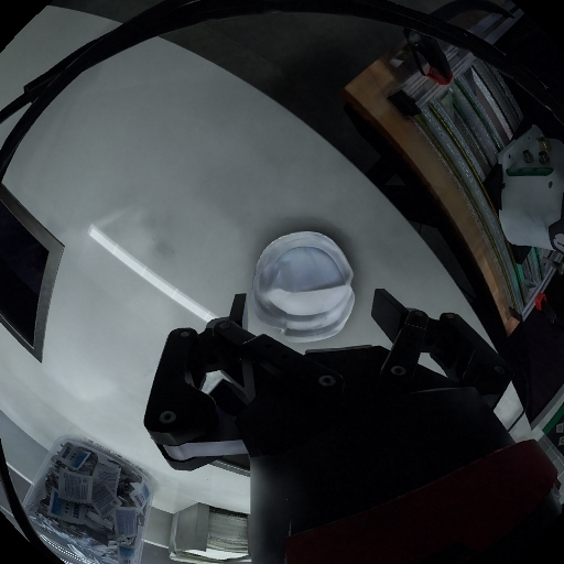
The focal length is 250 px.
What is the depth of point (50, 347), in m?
0.203
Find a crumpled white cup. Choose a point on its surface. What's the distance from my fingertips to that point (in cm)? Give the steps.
Where the fingertips would meet: at (309, 297), depth ≈ 17.5 cm
Crumpled white cup: at (307, 302), depth ≈ 19.4 cm
Forward = object depth − fingertip depth = 19.4 − 17.5 = 1.9 cm
Right of the fingertips ≈ 0.1 cm
Down from the fingertips ≈ 0.5 cm
Straight-line distance = √(forward² + right² + down²) = √(1.9² + 0.1² + 0.5²) = 2.0 cm
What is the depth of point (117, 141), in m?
0.147
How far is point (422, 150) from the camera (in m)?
0.262
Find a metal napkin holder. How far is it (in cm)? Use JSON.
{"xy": [195, 521], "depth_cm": 30.5}
